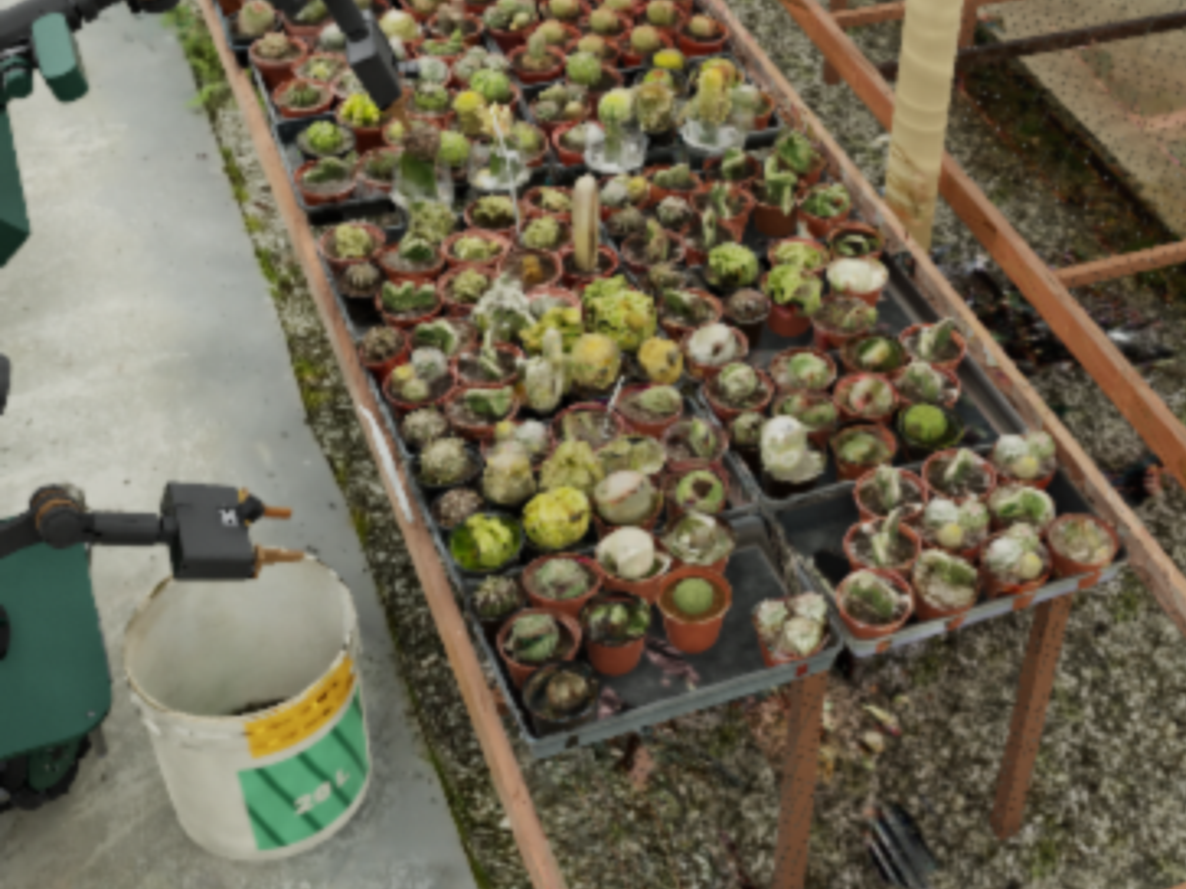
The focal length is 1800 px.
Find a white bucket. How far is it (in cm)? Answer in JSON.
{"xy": [259, 753], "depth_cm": 262.9}
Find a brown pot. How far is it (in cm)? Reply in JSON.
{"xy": [423, 367], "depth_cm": 254.7}
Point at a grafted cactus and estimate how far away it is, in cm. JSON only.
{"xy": [419, 165], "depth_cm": 287.0}
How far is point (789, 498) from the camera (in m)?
2.458
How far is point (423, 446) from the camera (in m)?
2.459
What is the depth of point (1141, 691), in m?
3.210
